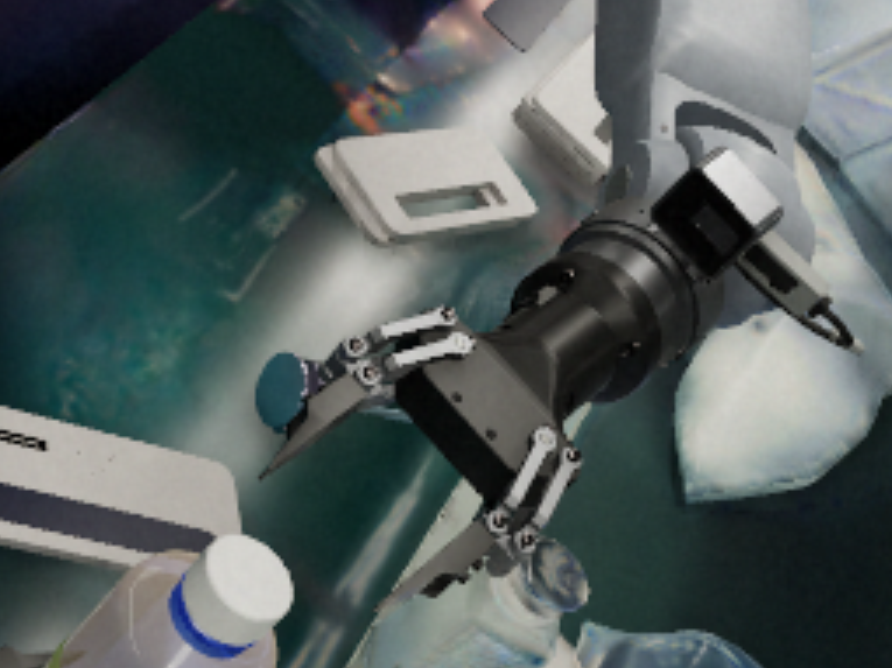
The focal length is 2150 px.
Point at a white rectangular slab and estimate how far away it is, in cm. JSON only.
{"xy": [19, 498], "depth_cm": 103.3}
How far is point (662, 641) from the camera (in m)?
1.15
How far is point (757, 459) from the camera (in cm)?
142.5
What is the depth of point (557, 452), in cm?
87.5
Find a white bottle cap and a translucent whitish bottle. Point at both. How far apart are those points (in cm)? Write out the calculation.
White bottle cap: pixel (239, 575), depth ~ 75.9 cm
Translucent whitish bottle: pixel (466, 648), depth ~ 105.5 cm
Difference across the image ~ 11.5 cm
Depth difference = 105.5 - 75.9 = 29.6 cm
Distance = sqrt(difference across the image**2 + depth difference**2) = sqrt(11.5**2 + 29.6**2) = 31.8 cm
